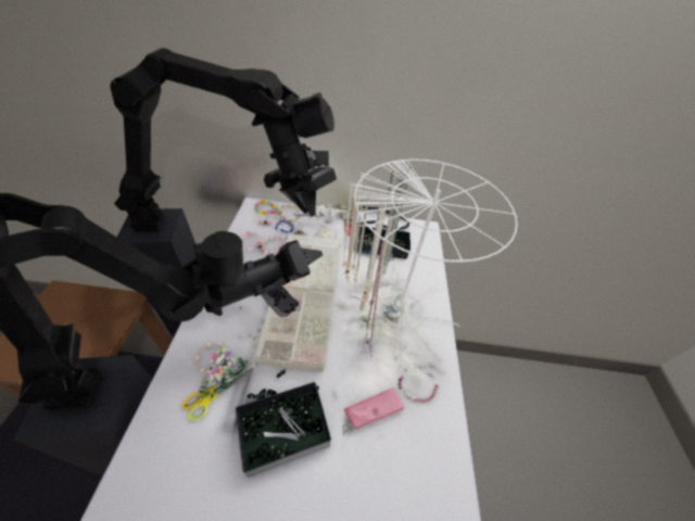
Question: Check whether the distance from the camera to the pink pack near (377, 407) is below 100 cm. (Y/N)
Answer: Y

Question: is the jewellery stand near (394, 310) further away than 180 cm from cam
(Y/N)
Answer: N

Question: Could you figure out which of the point at (213, 479) and the point at (190, 371) is farther away? Use a full sentence.
Answer: For the point at (213, 479) versus the point at (190, 371), the deeper object is the point at (190, 371).

Question: Give me the difference in range between the point at (326, 413) and the point at (242, 495), the first being farther. Use a full sentence.
Answer: The additional distance from the camera to the point at (326, 413), beyond the point at (242, 495), is 9.1 cm.

Question: What's the depth to the point at (217, 410)? Tell me briefly.
Answer: The camera depth at the point at (217, 410) is 59.2 cm.

